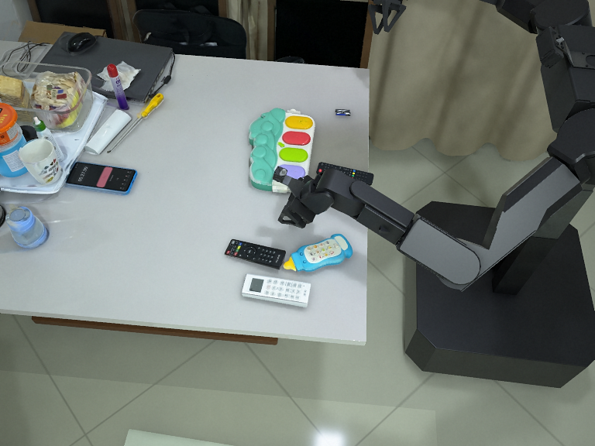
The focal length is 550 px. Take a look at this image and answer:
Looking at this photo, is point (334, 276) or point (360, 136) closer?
point (334, 276)

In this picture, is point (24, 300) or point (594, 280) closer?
point (24, 300)

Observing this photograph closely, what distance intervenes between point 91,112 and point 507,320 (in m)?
1.473

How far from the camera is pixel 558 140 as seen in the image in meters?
1.126

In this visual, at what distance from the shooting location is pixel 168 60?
173.5 centimetres

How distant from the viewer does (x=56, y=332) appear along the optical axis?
2043mm

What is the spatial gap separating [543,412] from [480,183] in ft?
3.357

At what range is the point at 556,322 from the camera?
1847 millimetres

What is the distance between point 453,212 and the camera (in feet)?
6.885

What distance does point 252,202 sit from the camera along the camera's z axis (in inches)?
56.39

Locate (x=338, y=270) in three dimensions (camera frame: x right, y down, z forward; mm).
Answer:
(98, 114, 1323)

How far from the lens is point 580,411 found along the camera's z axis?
193.0cm

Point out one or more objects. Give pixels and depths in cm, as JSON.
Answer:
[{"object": "white tray", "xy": [72, 147], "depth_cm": 151.8}, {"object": "white mug", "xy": [46, 164], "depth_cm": 138.1}, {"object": "blue cased smartphone", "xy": [110, 180], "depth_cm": 144.8}, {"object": "white half-round bar", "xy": [104, 135], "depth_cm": 152.8}, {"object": "white remote", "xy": [294, 289], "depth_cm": 125.9}, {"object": "black remote", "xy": [263, 252], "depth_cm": 132.3}]

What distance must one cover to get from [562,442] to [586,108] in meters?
1.258

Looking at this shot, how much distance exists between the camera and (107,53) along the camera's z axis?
5.656ft

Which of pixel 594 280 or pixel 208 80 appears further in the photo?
pixel 594 280

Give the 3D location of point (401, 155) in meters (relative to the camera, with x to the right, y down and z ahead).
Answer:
(0.491, -0.319, 2.597)

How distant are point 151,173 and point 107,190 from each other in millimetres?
122
